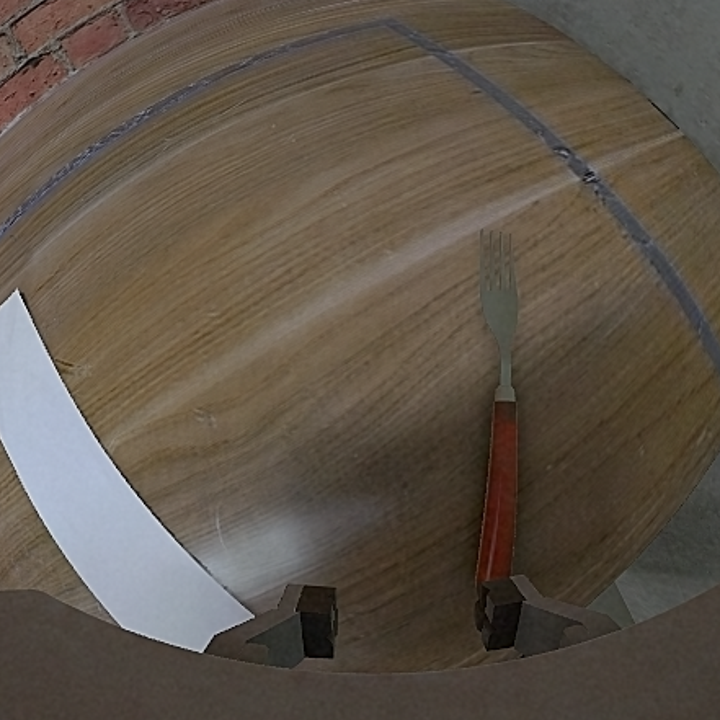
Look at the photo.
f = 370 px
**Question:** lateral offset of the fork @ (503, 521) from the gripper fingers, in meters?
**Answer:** I'd say 0.049 meters right.

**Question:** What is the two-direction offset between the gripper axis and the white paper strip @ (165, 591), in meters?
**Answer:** Go 0.121 meters left and 0.047 meters down.

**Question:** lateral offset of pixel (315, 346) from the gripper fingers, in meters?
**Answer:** I'd say 0.039 meters left.

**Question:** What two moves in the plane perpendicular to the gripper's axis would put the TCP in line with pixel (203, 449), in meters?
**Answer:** Go 0.096 meters left and 0.033 meters up.

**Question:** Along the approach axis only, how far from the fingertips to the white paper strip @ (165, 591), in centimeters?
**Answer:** 5.2 centimeters in the pointing direction.

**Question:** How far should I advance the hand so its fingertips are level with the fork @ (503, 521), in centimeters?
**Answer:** Around 5.3 centimeters forward.

